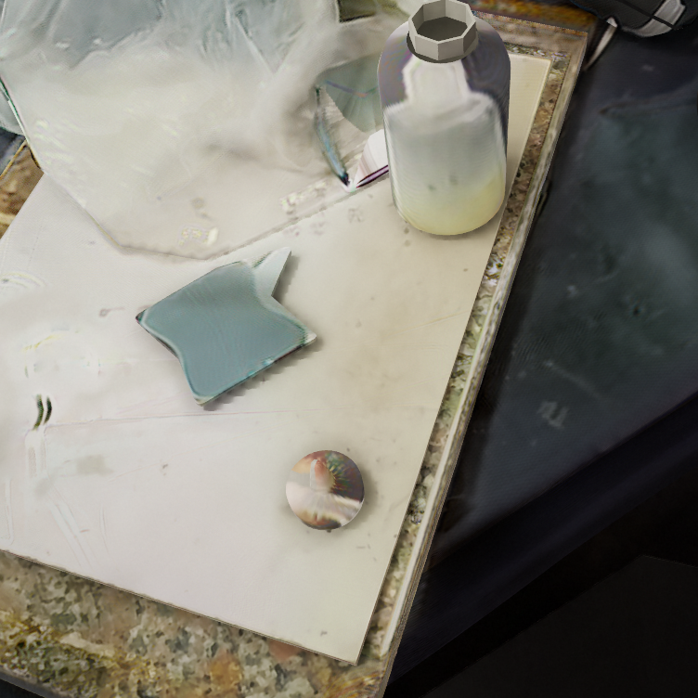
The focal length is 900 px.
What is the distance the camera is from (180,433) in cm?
47.1

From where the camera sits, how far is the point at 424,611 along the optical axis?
0.492 meters

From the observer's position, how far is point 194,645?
42.2 centimetres

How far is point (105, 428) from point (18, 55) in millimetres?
262

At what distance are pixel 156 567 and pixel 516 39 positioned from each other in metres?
0.400

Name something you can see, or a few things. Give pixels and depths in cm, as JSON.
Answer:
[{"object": "granite stone slab", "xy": [157, 665], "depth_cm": 41.9}]

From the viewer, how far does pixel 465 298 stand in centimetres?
49.3

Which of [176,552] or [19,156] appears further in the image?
[19,156]

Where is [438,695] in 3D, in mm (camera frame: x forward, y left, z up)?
(883, -87, -336)

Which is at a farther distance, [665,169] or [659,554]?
[659,554]

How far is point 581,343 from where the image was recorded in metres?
0.496

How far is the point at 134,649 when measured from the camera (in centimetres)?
42.4

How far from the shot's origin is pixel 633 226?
1.746 ft

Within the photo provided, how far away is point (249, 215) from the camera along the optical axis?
21.17 inches

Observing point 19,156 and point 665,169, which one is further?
point 19,156

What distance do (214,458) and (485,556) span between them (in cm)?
15.6

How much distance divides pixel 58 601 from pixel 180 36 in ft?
1.112

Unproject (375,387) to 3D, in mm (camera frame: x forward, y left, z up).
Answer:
(472, -14, -20)
